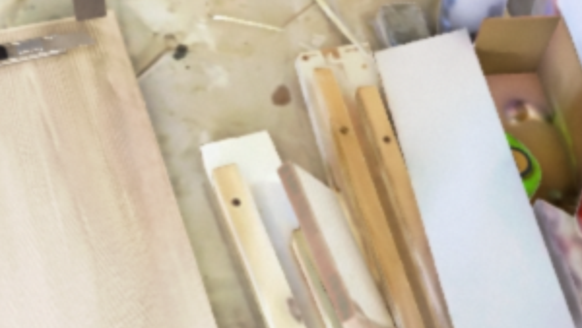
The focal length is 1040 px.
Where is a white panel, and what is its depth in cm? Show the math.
Location: (495, 294)
Endpoints: (431, 250), (535, 220)
Size in the image = sqrt((535 - 431)^2 + (250 - 220)^2) = 108 px
Actual size: about 9.5 cm
Depth = focal length * actual size / size in the image = 1040 * 9.5 / 108 = 91.5 cm
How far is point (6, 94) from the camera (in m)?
0.968
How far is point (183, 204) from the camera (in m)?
0.951
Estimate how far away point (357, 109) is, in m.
1.009
